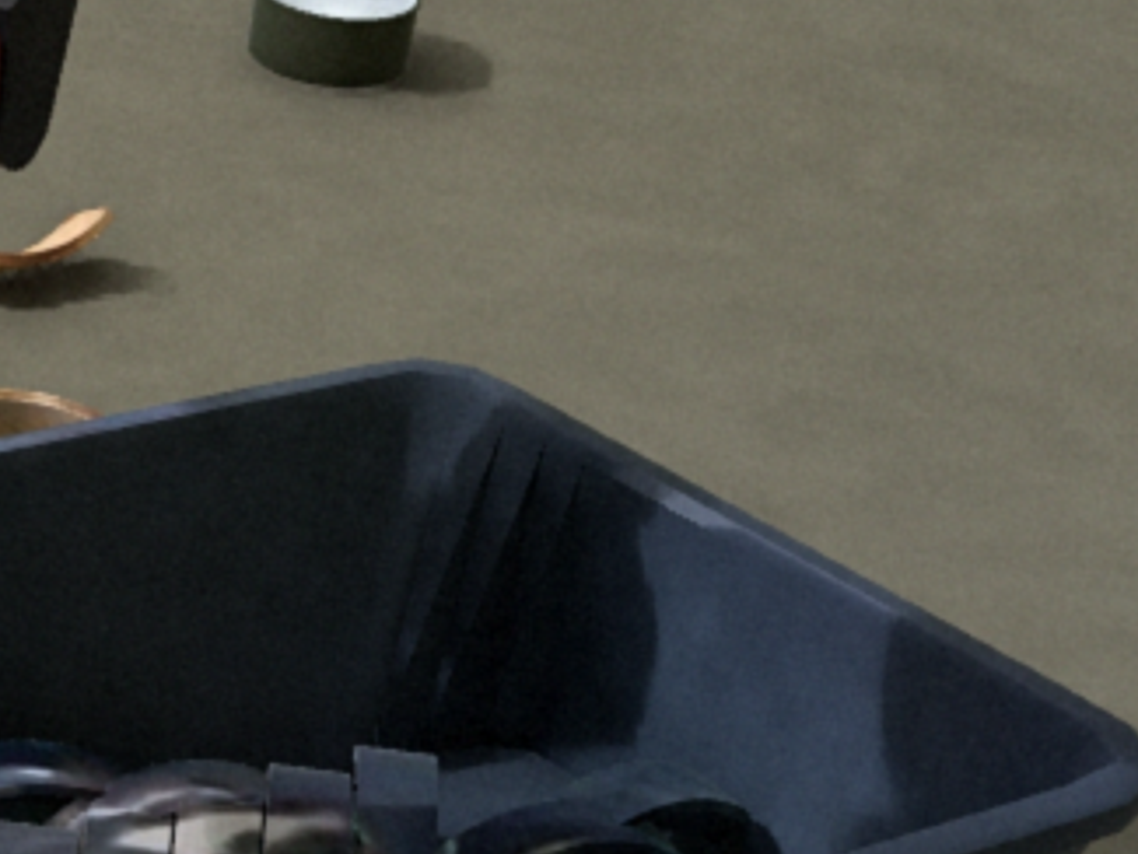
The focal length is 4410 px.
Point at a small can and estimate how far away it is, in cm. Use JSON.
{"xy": [344, 43], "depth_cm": 158.5}
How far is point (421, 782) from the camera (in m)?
1.10
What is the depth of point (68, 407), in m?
1.29
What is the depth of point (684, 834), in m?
1.13
